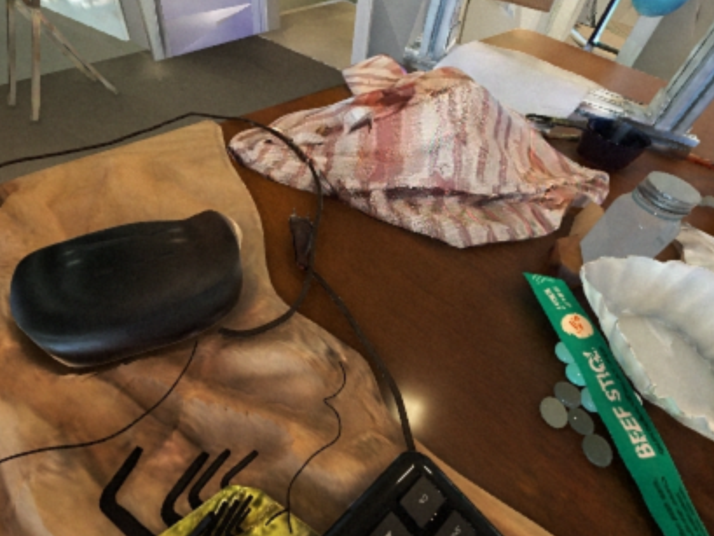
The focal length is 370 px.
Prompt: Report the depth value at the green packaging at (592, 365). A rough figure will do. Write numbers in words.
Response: twenty-seven centimetres

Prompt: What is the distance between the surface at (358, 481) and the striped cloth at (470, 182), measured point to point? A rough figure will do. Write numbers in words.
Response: thirty-one centimetres

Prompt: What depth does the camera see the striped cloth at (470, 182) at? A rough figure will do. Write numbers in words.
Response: forty centimetres

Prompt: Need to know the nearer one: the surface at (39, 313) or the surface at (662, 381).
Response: the surface at (39, 313)

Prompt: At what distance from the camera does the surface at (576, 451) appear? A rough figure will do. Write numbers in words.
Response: twenty-five centimetres

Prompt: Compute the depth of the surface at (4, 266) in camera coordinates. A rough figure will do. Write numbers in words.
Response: twenty-seven centimetres

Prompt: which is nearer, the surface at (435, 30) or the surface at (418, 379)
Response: the surface at (418, 379)

